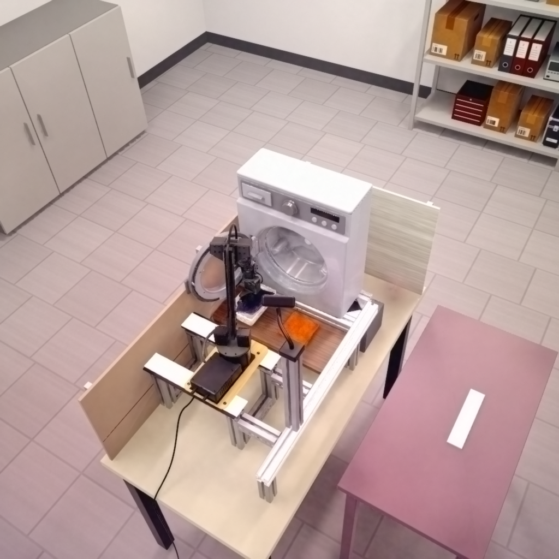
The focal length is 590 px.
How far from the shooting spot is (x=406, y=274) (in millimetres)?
2114

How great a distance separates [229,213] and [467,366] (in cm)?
204.7

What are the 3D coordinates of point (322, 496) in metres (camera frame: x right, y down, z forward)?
(0.177, 0.883, 2.403)

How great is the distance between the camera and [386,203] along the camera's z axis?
1945 millimetres

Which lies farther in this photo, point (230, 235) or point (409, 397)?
point (409, 397)

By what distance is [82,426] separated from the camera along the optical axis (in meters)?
2.663

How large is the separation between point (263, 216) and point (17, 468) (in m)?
1.672

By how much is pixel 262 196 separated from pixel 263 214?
0.059 metres

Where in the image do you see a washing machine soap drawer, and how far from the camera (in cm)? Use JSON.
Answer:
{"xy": [256, 192], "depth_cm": 170.0}

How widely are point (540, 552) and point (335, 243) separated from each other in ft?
4.969

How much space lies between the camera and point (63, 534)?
2340 mm

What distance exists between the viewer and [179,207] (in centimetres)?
368.3

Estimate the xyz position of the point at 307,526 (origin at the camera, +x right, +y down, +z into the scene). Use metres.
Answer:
(0.108, 0.972, 2.324)

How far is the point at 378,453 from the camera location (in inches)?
68.19

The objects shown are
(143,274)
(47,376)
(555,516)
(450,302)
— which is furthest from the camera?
(143,274)

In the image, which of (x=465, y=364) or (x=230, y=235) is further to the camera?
(x=465, y=364)

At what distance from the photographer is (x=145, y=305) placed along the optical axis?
10.306ft

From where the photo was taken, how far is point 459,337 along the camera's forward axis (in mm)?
2006
